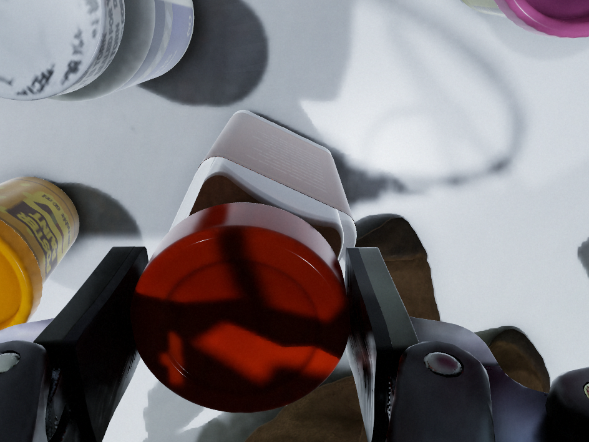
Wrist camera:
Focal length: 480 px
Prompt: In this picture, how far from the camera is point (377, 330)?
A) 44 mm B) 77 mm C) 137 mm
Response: B

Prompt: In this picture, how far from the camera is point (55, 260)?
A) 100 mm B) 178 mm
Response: B

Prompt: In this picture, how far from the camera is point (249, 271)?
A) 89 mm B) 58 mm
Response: A

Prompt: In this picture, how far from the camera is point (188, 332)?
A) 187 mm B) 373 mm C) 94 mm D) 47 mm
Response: C

